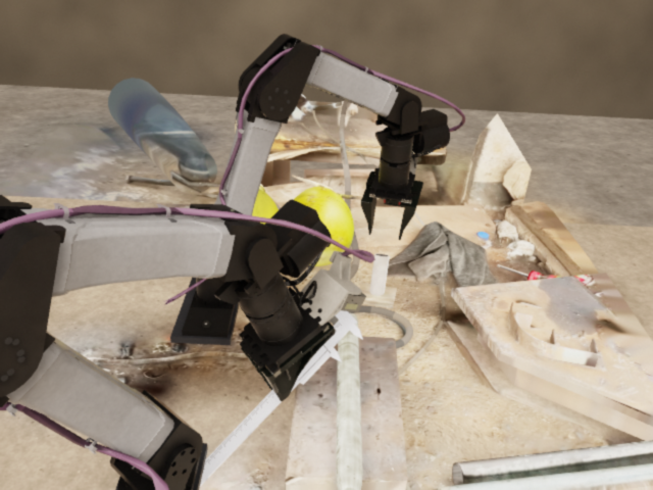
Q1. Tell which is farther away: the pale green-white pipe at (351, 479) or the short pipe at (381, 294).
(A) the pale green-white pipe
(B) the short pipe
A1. (B) the short pipe

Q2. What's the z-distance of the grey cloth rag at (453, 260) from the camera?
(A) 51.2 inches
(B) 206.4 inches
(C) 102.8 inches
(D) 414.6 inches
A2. (A) 51.2 inches

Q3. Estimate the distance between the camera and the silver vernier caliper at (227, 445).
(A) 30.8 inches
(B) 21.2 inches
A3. (A) 30.8 inches

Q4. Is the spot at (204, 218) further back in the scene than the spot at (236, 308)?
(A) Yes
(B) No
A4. (B) No

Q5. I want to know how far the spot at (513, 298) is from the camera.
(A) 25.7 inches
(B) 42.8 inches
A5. (B) 42.8 inches

